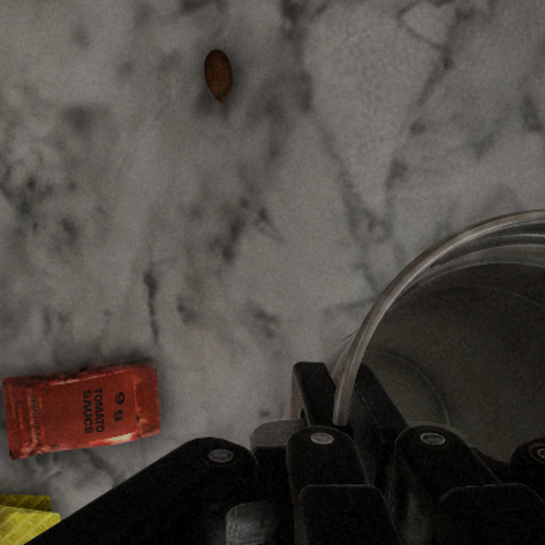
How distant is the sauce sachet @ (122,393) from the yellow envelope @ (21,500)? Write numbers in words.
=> three inches
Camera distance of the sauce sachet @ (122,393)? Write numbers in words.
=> twelve inches
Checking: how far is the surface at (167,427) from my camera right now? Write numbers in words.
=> twelve inches
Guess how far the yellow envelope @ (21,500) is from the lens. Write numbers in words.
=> twelve inches
